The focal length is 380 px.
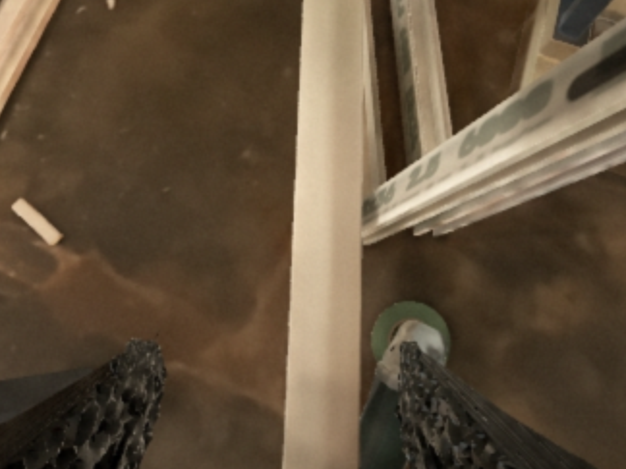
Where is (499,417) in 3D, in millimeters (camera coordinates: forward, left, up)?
(63, -30, -30)

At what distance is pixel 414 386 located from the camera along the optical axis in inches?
3.36

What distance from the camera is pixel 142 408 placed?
0.088 meters

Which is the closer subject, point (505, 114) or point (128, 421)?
point (128, 421)

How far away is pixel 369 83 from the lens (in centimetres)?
53.2

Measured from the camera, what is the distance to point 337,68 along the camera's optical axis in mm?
103

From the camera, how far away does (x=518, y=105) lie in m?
0.265

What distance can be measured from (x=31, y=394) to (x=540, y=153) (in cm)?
45.7

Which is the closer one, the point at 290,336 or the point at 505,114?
the point at 290,336

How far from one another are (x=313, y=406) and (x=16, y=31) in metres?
0.751

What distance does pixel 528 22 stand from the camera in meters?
0.566

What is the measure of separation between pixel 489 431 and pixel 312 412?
0.042 metres

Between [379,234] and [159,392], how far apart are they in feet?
1.352

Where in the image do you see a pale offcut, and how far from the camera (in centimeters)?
(51, 234), 50.8 centimeters

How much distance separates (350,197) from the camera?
9.8 centimetres

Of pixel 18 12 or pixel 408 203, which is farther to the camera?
pixel 18 12

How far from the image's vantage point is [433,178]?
1.138 feet

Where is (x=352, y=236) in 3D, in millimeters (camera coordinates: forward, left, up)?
(96, -10, 0)
